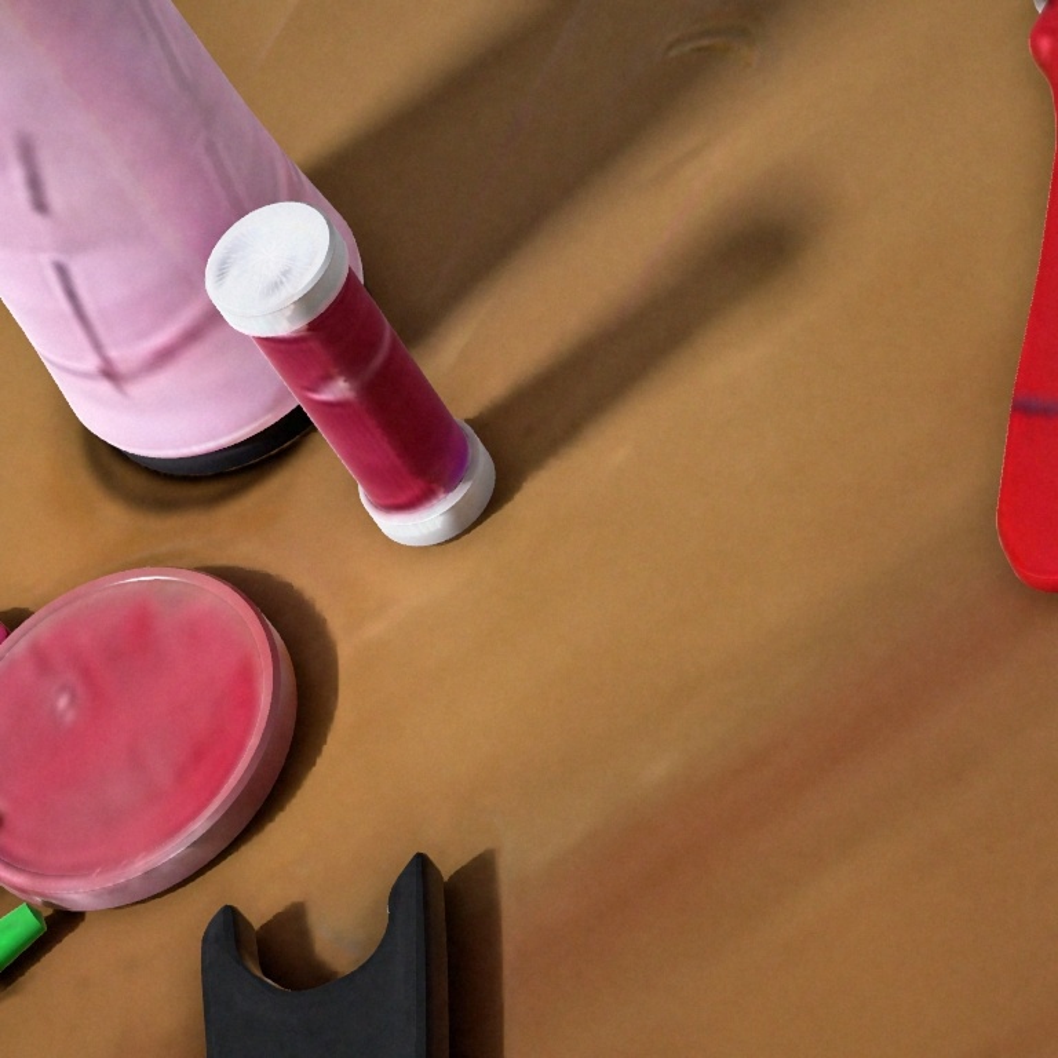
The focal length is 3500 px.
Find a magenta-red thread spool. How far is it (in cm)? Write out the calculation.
Position in the image: (334, 331)
Opposite edges: (303, 408), (400, 341)
Size in pixels = √((400 - 303)² + (408 - 341)²) = 118 px
Real size ≈ 1.7 cm
Depth = focal length × real size / size in pixels = 3500 × 1.7 / 118 = 50.4 cm
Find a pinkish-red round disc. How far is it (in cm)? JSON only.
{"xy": [123, 699], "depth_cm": 51.6}
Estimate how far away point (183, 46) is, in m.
0.504
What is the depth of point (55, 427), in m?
0.565
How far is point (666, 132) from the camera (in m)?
0.550
